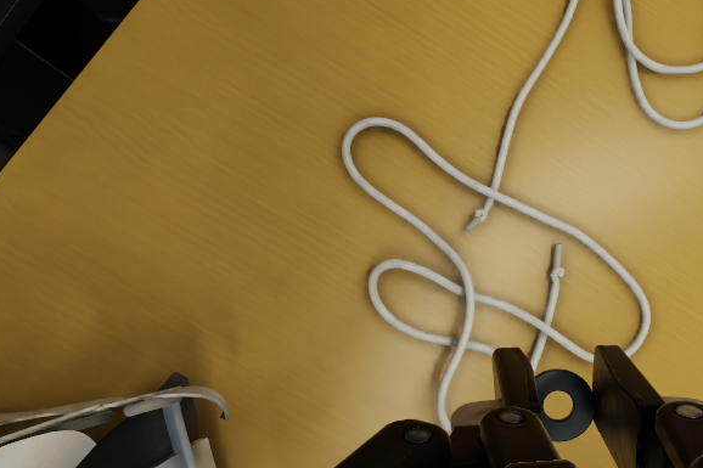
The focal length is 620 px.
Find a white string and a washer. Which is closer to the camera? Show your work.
White string: pixel (536, 354), depth ≈ 45.1 cm
Washer: pixel (581, 407), depth ≈ 16.6 cm
Comparison: 16.6 < 45.1
Closer to the camera: washer
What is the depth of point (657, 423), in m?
0.121
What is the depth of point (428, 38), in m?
0.463
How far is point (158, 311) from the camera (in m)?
0.433
